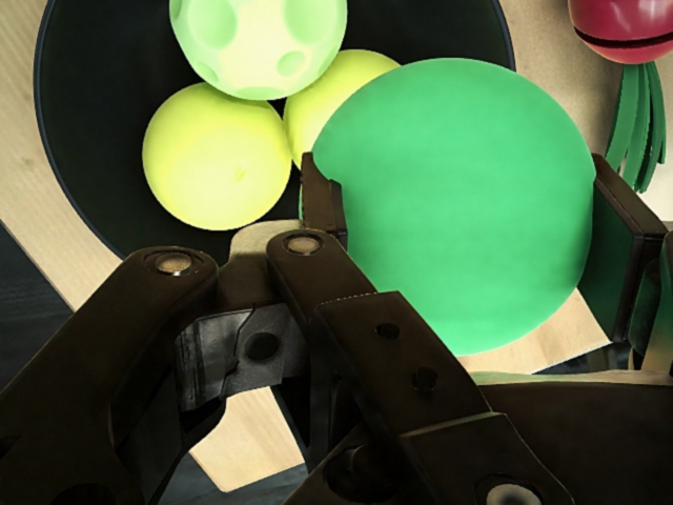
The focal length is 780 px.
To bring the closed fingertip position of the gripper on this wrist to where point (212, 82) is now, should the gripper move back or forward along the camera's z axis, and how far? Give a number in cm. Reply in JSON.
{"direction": "forward", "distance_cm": 11.8}

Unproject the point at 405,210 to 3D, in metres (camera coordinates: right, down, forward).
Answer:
(0.012, -0.007, 0.132)

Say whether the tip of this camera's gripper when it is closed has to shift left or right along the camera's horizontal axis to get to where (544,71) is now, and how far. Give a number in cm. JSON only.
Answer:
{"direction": "right", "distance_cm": 7.0}

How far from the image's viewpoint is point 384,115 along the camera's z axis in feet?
0.46

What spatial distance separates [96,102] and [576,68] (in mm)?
206

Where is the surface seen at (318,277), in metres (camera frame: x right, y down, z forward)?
(-0.003, 0.003, 0.107)

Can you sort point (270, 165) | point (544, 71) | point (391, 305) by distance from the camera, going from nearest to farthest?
point (391, 305), point (270, 165), point (544, 71)

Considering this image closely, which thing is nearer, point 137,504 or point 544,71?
point 137,504

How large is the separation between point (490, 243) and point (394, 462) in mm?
62

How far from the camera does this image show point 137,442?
0.303ft

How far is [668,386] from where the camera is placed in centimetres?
9.3

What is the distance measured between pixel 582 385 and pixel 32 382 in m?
0.06

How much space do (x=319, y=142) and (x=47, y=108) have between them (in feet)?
0.52

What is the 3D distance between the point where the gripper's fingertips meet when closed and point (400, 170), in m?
0.03

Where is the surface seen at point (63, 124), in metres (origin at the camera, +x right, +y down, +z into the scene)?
(-0.100, -0.047, 0.285)

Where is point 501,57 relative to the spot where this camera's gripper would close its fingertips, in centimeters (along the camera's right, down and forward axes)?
(3.6, -5.7, 11.2)

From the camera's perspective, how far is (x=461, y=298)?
136 mm

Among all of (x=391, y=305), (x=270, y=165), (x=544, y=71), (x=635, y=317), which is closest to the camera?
(x=391, y=305)

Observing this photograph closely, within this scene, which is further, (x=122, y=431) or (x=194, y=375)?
(x=194, y=375)

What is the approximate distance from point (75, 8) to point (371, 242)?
0.607 ft

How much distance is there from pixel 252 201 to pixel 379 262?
0.17 metres

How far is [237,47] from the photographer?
26.3 centimetres

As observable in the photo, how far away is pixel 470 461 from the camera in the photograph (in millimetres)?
72

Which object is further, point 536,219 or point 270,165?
point 270,165

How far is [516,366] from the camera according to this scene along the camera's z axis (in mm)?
432

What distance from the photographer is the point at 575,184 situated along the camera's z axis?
0.14 meters

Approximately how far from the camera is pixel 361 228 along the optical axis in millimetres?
137
